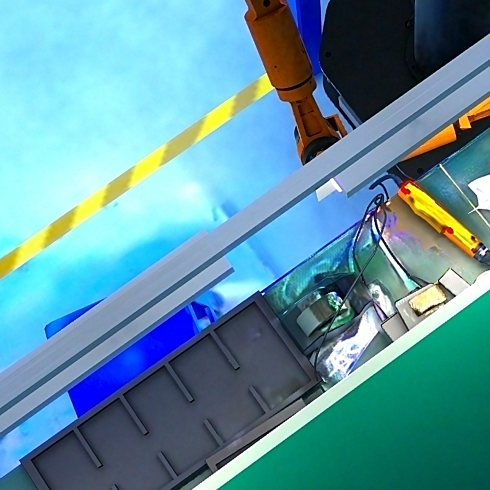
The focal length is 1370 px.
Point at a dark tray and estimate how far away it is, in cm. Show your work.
Position in the image: (72, 466)
Edges: (136, 376), (203, 469)
Apparent size = sqrt((203 - 136)^2 + (469 - 376)^2) = 115 px
Physical size: about 19.3 cm
Depth = focal length * physical size / apparent size = 1370 * 19.3 / 115 = 229.9 cm
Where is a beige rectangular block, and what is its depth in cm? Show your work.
Position in the image: (432, 295)
Edges: (412, 309), (442, 290)
Apparent size = sqrt((442 - 412)^2 + (309 - 290)^2) = 36 px
Physical size: about 5.8 cm
Depth = focal length * physical size / apparent size = 1370 * 5.8 / 36 = 220.7 cm
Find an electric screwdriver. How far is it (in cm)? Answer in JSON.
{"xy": [444, 219], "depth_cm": 233.0}
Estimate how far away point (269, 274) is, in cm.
309.7
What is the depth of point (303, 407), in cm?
227.1
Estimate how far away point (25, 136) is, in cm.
322.1
